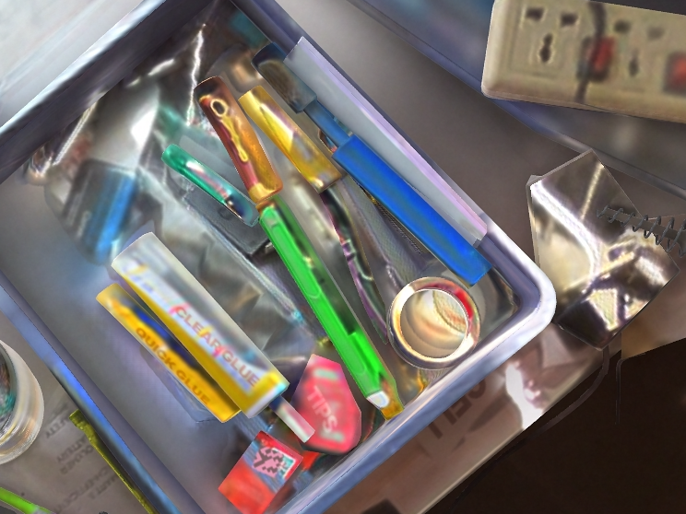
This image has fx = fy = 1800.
What's the distance from my viewpoint to pixel (53, 148) in cm? Write numbers in words.
Answer: One hundred nine centimetres.
140 centimetres: is pixel (219, 259) farther than that from the camera? True or false?
Answer: False.
Please report the distance between the lens and the power strip at (549, 57). Give it in cm. Write numbers in words.
Answer: One hundred five centimetres.
Could you estimate how far pixel (268, 165) is from the camera in cm? Write numbers in words.
Answer: One hundred eight centimetres.
How much distance separates the camera from pixel (73, 228) in cm? Write numbers in words.
Answer: One hundred nine centimetres.
